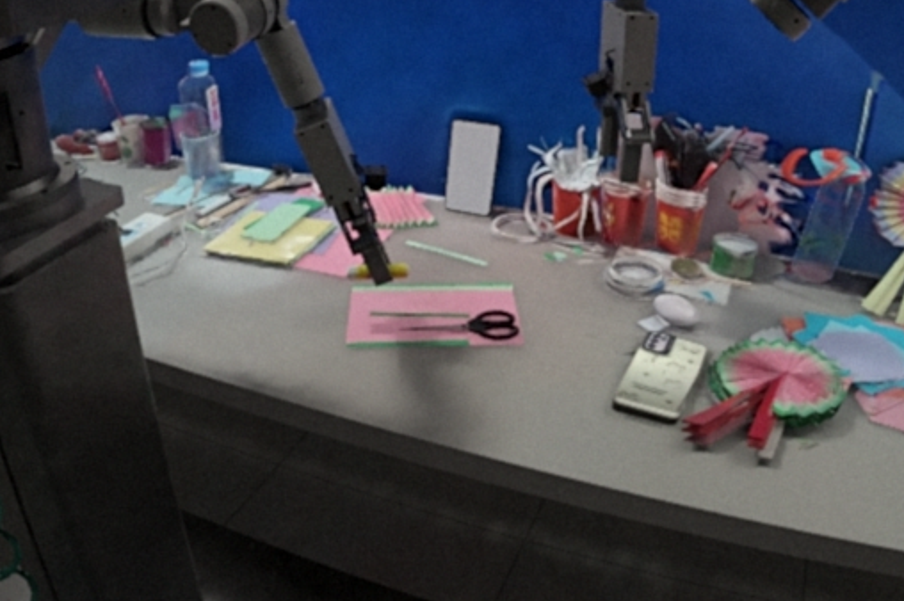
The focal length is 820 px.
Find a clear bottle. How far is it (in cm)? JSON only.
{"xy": [205, 120], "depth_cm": 136.0}
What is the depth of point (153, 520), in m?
0.76
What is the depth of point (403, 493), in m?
1.76
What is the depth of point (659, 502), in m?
0.70
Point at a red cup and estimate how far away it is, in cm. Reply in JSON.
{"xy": [572, 171], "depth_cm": 118.2}
